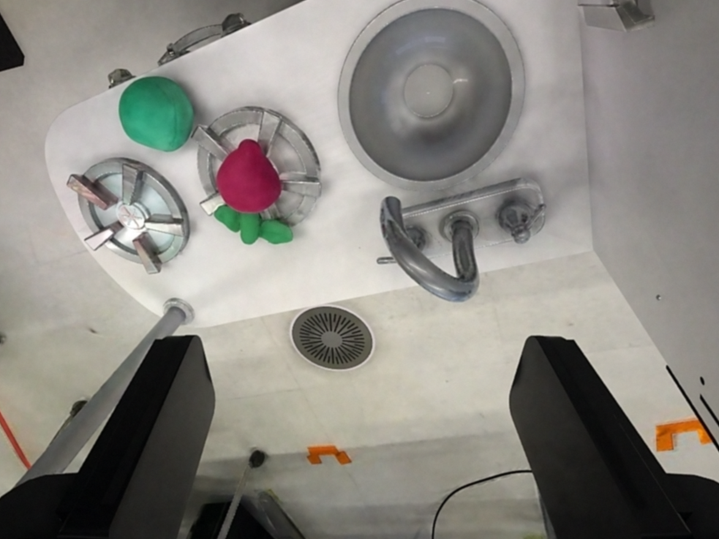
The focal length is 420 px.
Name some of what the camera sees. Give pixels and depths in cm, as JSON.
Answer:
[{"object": "sink basin", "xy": [453, 52], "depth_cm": 41.5}, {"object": "tap knob", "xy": [511, 215], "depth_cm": 39.3}, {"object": "pink toy radish", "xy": [247, 191], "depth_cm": 38.9}, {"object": "green ball", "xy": [160, 99], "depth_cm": 37.6}, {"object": "toy tap spout", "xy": [466, 269], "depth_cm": 34.4}]

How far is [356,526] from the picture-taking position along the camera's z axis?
1.65 meters

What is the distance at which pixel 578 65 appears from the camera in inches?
14.22

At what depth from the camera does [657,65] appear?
234 mm

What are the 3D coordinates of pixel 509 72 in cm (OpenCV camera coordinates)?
(12.8, -16.8, 37.3)

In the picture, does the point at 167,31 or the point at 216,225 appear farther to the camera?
the point at 167,31

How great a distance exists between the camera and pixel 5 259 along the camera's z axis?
1.17 metres

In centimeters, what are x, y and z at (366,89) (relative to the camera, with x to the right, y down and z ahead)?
(0.6, -17.7, 42.5)

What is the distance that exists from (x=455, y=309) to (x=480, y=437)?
0.49 metres

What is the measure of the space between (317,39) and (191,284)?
1.088 ft

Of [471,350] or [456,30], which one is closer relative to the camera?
[456,30]

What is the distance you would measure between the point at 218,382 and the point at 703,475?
1.45m

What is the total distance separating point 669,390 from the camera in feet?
3.47

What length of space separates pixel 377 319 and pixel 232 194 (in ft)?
2.42

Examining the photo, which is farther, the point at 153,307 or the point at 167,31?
the point at 167,31

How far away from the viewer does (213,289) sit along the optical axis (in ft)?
1.78

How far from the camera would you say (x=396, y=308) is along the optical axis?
3.455ft

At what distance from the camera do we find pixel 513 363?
108.8cm
